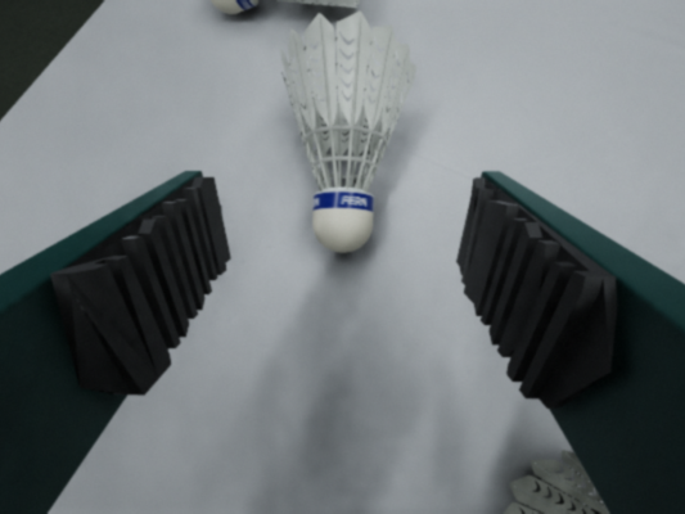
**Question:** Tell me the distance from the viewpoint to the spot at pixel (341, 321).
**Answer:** 5.5 in.

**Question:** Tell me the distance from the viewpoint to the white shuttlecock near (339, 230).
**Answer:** 4.9 in.

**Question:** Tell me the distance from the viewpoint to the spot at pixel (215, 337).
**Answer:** 5.4 in.

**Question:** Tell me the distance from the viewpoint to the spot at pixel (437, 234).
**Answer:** 5.8 in.

